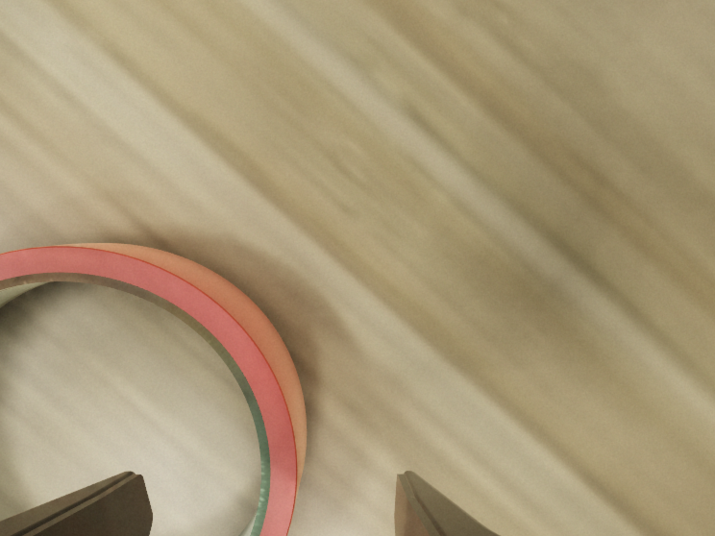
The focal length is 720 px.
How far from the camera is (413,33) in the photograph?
0.16 metres

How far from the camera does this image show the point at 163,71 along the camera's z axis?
0.525 ft

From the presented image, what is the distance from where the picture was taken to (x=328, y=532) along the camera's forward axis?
0.559 ft

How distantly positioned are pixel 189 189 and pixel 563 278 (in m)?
0.09

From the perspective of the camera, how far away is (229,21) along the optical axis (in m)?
0.16

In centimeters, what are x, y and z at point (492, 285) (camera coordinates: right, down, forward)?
(3.1, 0.4, 16.6)

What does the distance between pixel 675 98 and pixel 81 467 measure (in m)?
0.16

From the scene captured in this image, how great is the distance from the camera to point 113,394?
0.546 feet

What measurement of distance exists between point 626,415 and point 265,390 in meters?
0.09

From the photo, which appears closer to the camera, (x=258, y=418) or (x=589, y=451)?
(x=258, y=418)

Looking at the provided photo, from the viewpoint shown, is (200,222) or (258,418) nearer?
(258,418)

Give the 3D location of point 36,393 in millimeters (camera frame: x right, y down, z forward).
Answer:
(-74, 29, 166)

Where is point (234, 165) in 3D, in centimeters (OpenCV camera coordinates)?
(-2.7, -2.3, 16.2)

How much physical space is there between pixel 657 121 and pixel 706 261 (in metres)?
0.03

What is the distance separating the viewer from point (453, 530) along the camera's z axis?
7.4 cm

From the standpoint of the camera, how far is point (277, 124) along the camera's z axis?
0.16 metres

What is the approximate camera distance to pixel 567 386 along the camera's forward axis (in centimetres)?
16.8

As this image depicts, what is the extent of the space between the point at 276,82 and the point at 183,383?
72mm

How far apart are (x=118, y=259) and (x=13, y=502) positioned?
0.07 meters

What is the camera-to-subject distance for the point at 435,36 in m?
0.16
